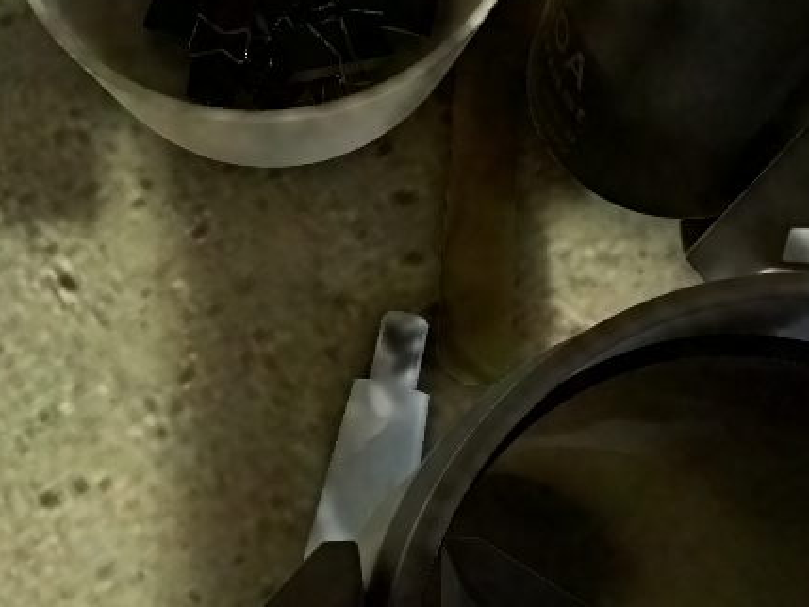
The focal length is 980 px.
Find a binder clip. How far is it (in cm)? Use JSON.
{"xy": [344, 55], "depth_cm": 33.1}
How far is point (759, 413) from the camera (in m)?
0.13
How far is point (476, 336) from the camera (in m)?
0.34
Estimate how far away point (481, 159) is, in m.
0.35
